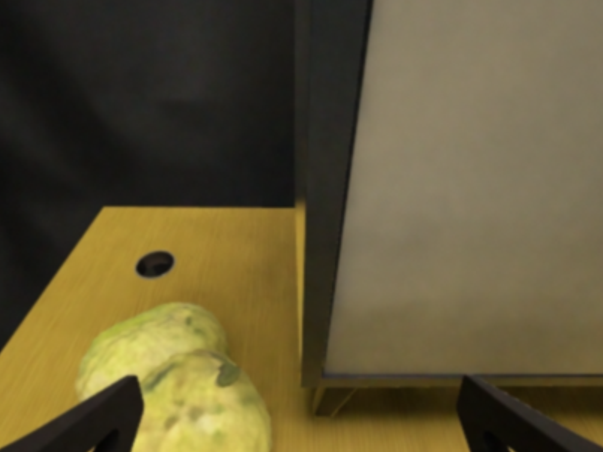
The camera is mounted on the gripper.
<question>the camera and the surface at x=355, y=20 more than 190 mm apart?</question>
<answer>Nope.</answer>
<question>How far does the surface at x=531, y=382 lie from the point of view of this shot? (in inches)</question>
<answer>About 10.2 in.</answer>
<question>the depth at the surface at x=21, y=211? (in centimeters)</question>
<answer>About 68.2 cm.</answer>
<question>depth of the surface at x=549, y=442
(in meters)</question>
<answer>About 0.066 m.</answer>
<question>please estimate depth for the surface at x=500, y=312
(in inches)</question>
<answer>About 7.9 in.</answer>
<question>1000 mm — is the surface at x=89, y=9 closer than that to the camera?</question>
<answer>Yep.</answer>
